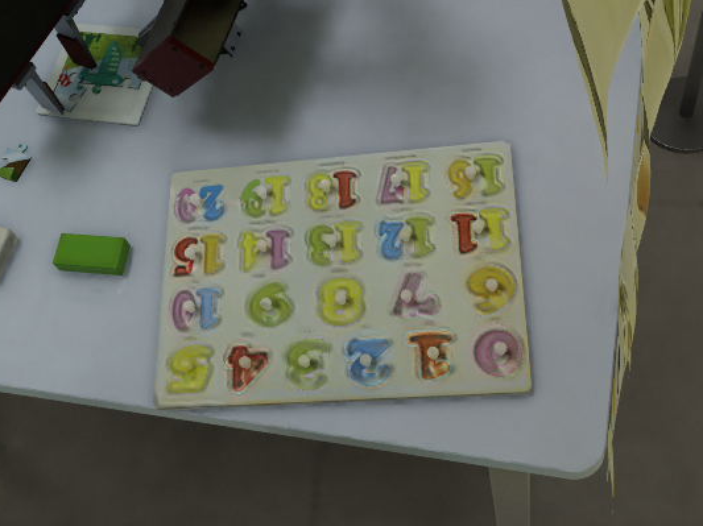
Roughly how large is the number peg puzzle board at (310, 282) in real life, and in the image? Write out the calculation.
Actual size ≈ 28.7 cm
Endpoints: (162, 294), (520, 266)
Size in the image = √((520 − 162)² + (294 − 266)²) = 359 px
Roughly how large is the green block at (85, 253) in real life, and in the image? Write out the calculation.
Actual size ≈ 6.3 cm
Endpoints: (55, 251), (127, 257)
Size in the image = √((127 − 55)² + (257 − 251)²) = 72 px
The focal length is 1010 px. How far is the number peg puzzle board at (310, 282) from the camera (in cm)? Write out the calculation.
Distance from the camera = focal length × actual size / size in the image = 1010 × 28.7 / 359 = 80.7 cm
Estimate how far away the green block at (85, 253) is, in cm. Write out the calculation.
Distance from the camera = focal length × actual size / size in the image = 1010 × 6.3 / 72 = 88.4 cm
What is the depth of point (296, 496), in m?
1.495
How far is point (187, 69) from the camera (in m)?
0.800
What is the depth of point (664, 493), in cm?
138.5
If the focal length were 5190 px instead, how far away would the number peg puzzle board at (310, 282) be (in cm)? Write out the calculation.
Distance from the camera = focal length × actual size / size in the image = 5190 × 28.7 / 359 = 414.9 cm
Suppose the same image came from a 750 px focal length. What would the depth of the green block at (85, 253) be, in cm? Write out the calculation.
Distance from the camera = focal length × actual size / size in the image = 750 × 6.3 / 72 = 65.6 cm
